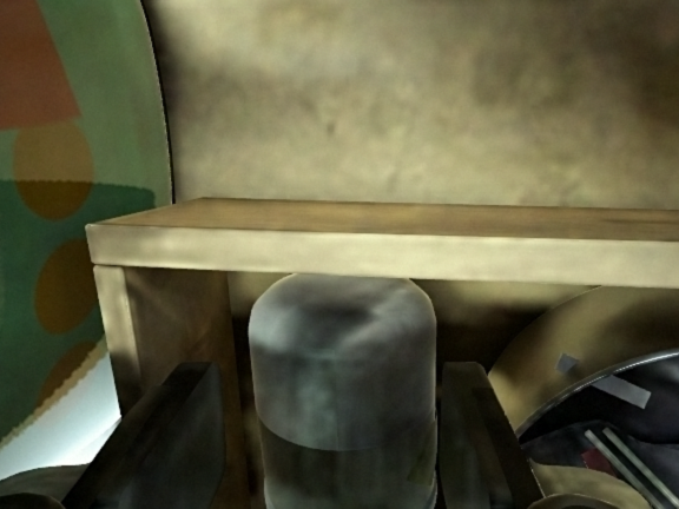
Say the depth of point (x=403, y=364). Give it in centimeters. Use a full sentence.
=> From where the picture was taken, point (x=403, y=364) is about 9.3 centimeters away.
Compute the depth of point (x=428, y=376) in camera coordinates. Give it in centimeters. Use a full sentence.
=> The distance between the lens and point (x=428, y=376) is 10.0 centimeters.
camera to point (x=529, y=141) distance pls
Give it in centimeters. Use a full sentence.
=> From the viewpoint of this photo, point (x=529, y=141) is 10.8 centimeters away.
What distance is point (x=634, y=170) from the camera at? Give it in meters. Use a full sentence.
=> Looking through the camera, point (x=634, y=170) is about 0.106 meters away.
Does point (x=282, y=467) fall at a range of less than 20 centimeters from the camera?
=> yes
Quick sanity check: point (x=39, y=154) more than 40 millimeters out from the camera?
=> yes
